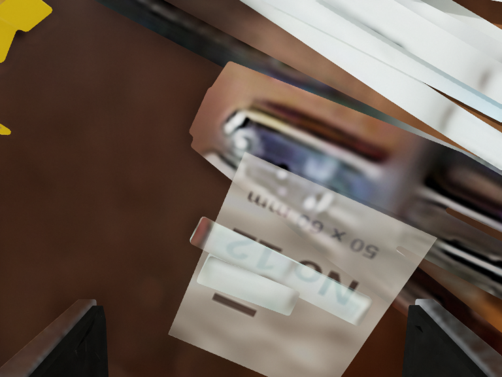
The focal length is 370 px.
Aligning with the spot at pixel (441, 190). Lateral correction? Vertical correction? No need to be exact. Tell me briefly.
Approximately 5 cm right and 4 cm up.
Do we move right or left to line up with the spot at pixel (35, 6)? Tell me briefly.
That's left.
Robot, how far forward along the tool axis is the spot at pixel (204, 34) from your fingertips? No need to be exact. Tell me briefly.
3 cm more.
Along the line the hand is pointing, how far ahead of the fingertips does the spot at pixel (35, 6) lie? No need to be exact. Tell me briefly.
Around 2 cm forward.
From the wrist cam's point of view, where is the spot at pixel (204, 34) relative to the gripper's aim, horizontally and vertically? No need to be exact. Tell me briefly.
Translate 1 cm left and 8 cm up.
